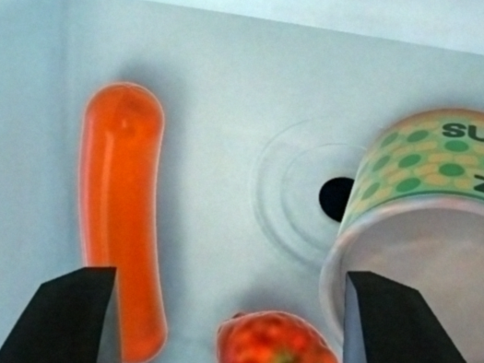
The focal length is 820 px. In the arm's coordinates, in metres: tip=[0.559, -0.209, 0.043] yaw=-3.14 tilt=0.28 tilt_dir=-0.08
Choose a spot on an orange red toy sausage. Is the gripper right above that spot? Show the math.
Orange red toy sausage: pixel (131, 134)
Where the gripper would land: (340, 80)
Error right in the image ≈ -0.060 m
Error up in the image ≈ -0.016 m
Image right, in the arm's axes = (cos(yaw), sin(yaw)) = (cos(-3.14), sin(-3.14)) = (-1.000, -0.002)
Image up, in the arm's axes = (-sin(yaw), cos(yaw)) = (0.002, -1.000)
Move = error right * image right + error up * image up = -0.060 * (-1.000, -0.002) + (-0.016) * (0.002, -1.000) = (0.060, 0.016) m
Target = tip + move = (0.559, -0.209) + (0.060, 0.016) = (0.619, -0.193) m
Distance to move = sqrt(0.060^2 + 0.016^2) = 0.062 m
Lined up (within 0.02 m)? 0.062 >= 0.02, so no
